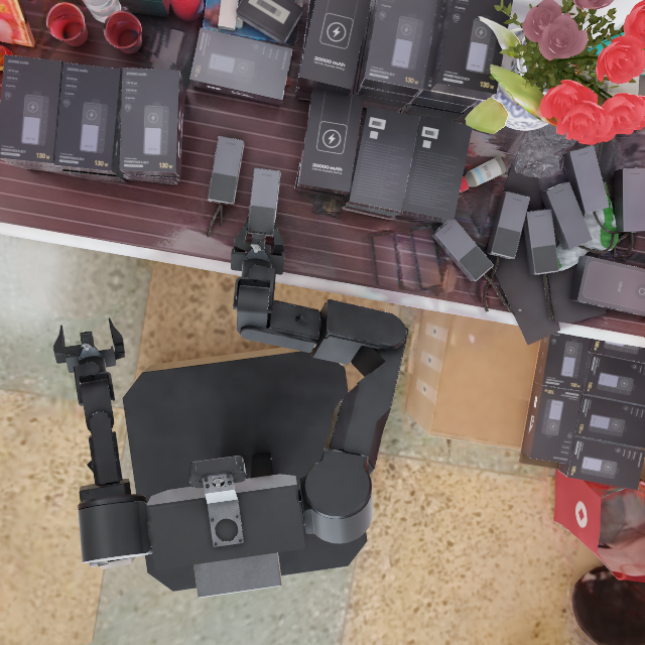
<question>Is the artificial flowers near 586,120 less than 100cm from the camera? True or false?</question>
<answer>false</answer>
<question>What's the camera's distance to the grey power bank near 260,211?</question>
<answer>195cm</answer>
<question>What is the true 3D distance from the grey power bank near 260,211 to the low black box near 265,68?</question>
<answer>28cm</answer>
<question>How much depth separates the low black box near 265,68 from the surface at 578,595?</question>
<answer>99cm</answer>
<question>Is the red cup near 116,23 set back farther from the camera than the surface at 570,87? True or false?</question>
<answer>true</answer>
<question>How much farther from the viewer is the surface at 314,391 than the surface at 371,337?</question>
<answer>78cm</answer>
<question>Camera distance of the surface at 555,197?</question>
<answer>201cm</answer>
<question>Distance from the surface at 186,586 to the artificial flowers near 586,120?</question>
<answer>175cm</answer>
